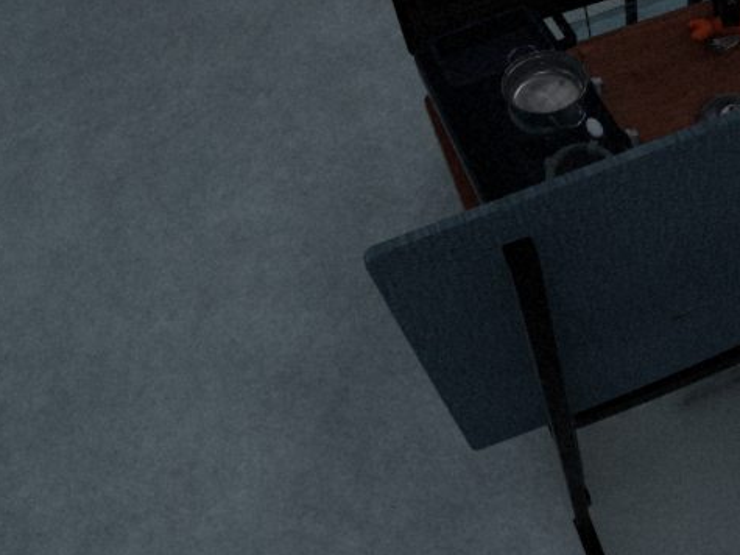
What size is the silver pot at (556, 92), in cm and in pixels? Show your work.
Real span ≈ 9.9 cm
Opposite edges: (501, 82), (585, 90)
Span in the image = √((585 - 501)² + (90 - 82)²) = 84 px
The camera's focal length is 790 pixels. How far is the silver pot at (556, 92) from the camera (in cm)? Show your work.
Depth = focal length · real span / span in the image = 790 · 9.9 / 84 = 93.1 cm
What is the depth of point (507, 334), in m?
0.66
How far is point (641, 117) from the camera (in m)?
0.95
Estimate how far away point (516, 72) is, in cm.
92.7
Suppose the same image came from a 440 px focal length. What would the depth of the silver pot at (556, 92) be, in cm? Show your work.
Depth = focal length · real span / span in the image = 440 · 9.9 / 84 = 51.9 cm
